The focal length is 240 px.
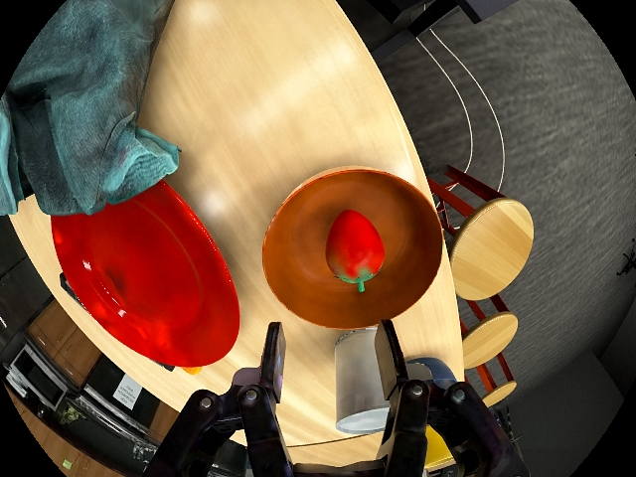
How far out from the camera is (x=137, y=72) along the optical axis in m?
0.104

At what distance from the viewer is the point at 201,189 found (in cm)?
17.1

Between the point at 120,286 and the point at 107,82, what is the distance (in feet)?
0.746

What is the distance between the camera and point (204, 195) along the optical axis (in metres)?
0.173

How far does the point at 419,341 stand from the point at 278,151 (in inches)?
10.08

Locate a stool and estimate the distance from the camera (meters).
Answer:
[507,234], 0.531 meters

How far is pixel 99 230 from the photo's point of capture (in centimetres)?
18.0

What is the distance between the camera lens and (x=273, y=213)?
0.181 m

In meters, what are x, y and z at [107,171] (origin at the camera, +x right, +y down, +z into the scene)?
(-0.139, -0.044, 0.110)

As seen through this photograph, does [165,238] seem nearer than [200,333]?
Yes

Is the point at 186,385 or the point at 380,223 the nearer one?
the point at 380,223

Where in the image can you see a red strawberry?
[353, 235]

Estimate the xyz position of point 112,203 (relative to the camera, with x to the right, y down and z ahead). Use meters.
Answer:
(-0.151, -0.026, 0.128)

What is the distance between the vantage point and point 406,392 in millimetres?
74

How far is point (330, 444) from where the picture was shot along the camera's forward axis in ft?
1.452

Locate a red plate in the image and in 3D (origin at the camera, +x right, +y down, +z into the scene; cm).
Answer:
(125,277), at (-21.8, 4.4, 20.7)

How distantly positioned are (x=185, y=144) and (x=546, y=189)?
1923mm

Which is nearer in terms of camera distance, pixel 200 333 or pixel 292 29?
pixel 292 29

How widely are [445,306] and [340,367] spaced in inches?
5.08

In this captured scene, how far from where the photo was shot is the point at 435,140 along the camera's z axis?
101.3cm
